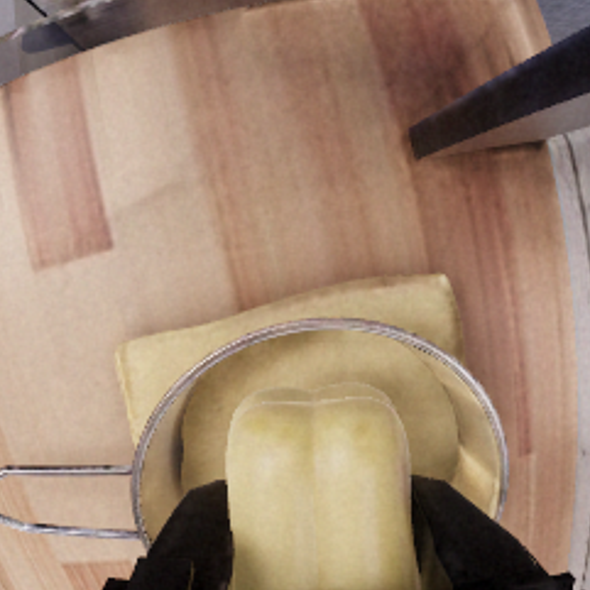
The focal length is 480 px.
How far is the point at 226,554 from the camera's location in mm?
76

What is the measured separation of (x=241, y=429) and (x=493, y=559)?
2.09 inches

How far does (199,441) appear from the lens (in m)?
0.137

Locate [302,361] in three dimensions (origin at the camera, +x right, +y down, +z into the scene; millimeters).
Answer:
(2, 19, 134)

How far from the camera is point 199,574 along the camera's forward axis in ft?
0.230

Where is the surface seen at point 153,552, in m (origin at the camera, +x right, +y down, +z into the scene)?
(-0.025, 0.047, 0.075)

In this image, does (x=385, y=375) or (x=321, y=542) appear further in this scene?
(x=385, y=375)

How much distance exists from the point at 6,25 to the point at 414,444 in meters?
0.853

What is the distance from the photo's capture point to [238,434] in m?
0.084

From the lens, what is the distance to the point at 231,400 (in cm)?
13.5

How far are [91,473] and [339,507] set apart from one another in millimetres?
68

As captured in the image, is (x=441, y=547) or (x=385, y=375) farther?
(x=385, y=375)

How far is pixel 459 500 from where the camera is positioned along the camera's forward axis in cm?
9.5

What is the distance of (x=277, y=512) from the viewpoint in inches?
3.07

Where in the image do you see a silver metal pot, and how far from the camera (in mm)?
[157, 478], 123 mm

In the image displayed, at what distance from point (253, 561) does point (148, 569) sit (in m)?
0.021

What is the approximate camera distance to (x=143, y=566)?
6.7 cm
